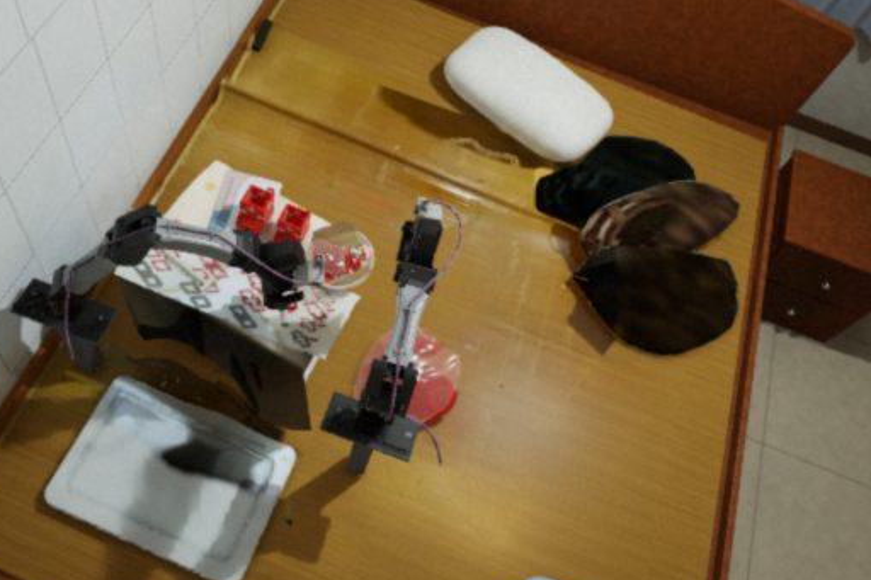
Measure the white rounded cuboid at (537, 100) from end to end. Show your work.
Actual span ≈ 59.3 cm
Opposite edges: (464, 44), (593, 144)
Apparent span = √((593 - 464)² + (144 - 44)²) = 163 px
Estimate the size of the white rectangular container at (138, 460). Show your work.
Actual span ≈ 54.7 cm
Opposite edges: (80, 434), (268, 521)
Apparent span = √((268 - 80)² + (521 - 434)²) = 207 px
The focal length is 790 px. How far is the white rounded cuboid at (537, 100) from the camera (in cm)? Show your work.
Depth = focal length · actual span / apparent span = 790 · 59.3 / 163 = 287.4 cm
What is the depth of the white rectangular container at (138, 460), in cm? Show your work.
Depth = focal length · actual span / apparent span = 790 · 54.7 / 207 = 208.8 cm
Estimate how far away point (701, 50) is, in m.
2.95
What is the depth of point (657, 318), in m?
2.51
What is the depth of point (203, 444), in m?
2.13
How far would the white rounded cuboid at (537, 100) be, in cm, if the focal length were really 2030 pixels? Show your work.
Depth = focal length · actual span / apparent span = 2030 · 59.3 / 163 = 738.5 cm
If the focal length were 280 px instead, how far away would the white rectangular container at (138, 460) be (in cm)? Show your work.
Depth = focal length · actual span / apparent span = 280 · 54.7 / 207 = 74.0 cm
